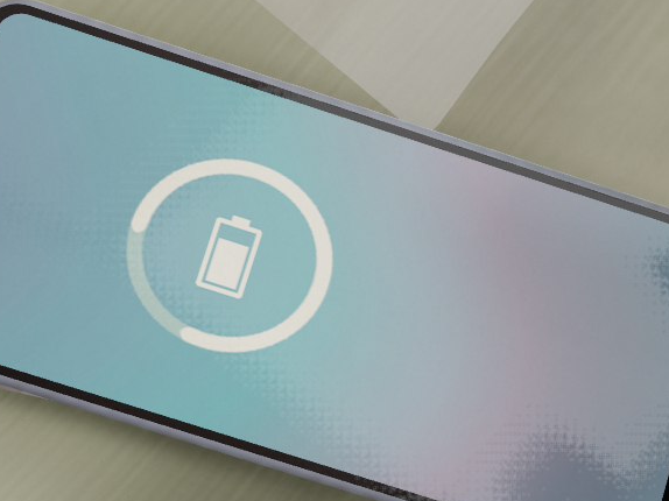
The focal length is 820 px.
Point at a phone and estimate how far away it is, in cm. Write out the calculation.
Position in the image: (139, 152)
Endpoints: (259, 463), (374, 110)
Apparent size = √((374 − 259)² + (463 − 110)²) = 371 px
True size ≈ 7.2 cm
Distance from the camera = focal length × true size ÷ apparent size = 820 × 7.2 ÷ 371 = 15.9 cm
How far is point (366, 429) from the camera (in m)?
0.157
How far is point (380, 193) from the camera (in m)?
0.160
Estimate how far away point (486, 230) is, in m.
0.161
